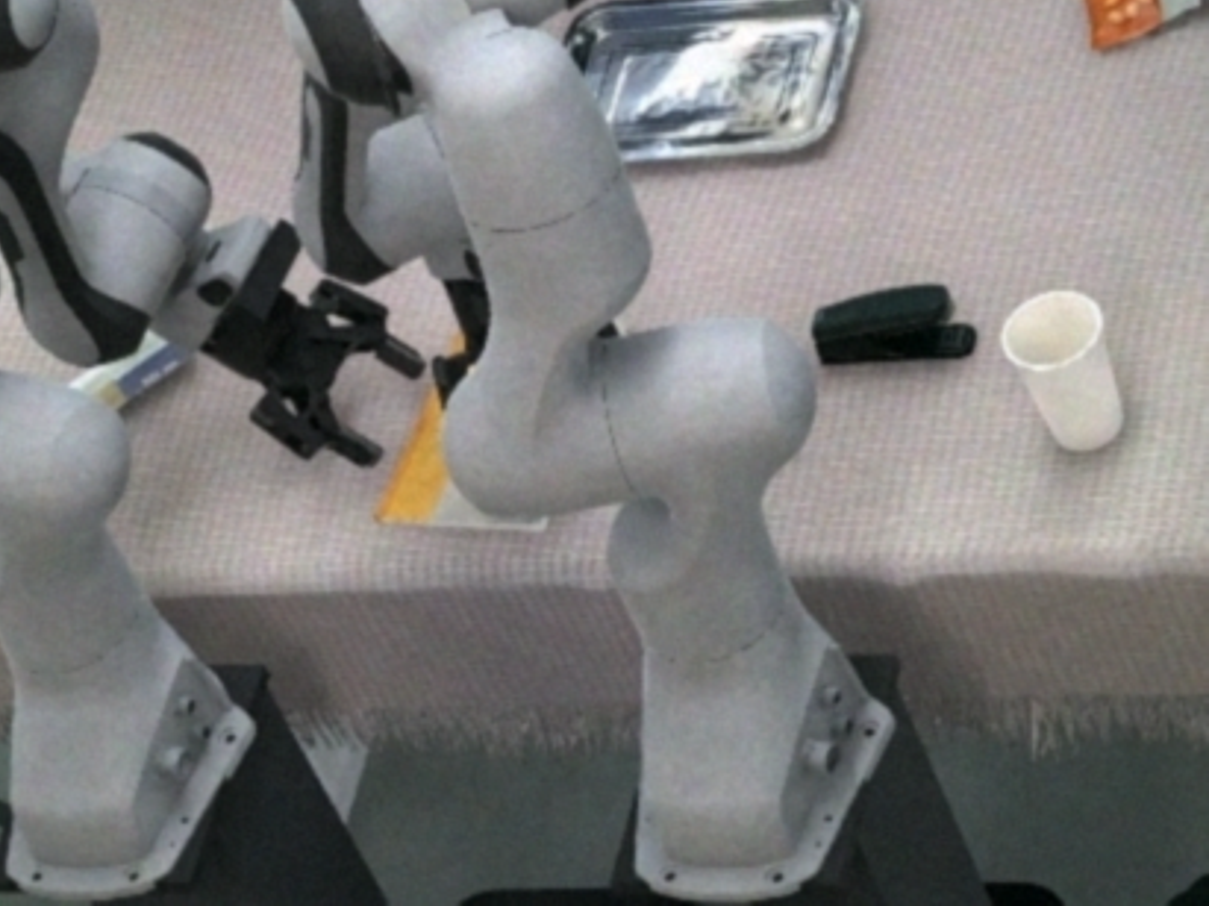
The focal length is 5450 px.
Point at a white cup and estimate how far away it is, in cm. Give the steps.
Position in the image: (1051, 325)
Endpoints: (1045, 294), (1077, 449)
Apparent size = sqrt((1077 - 1045)**2 + (449 - 294)**2) = 158 px
True size ~ 11.7 cm
Depth = focal length * true size / apparent size = 5450 * 11.7 / 158 = 403.6 cm
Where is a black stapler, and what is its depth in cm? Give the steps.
Position in the image: (925, 330)
Endpoints: (812, 329), (946, 321)
Apparent size = sqrt((946 - 812)**2 + (329 - 321)**2) = 134 px
True size ~ 10.4 cm
Depth = focal length * true size / apparent size = 5450 * 10.4 / 134 = 423.0 cm
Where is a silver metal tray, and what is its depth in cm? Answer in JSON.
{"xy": [701, 75], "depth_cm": 438.2}
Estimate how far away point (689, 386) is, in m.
3.587
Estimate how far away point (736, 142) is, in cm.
431.3
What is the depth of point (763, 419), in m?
3.584
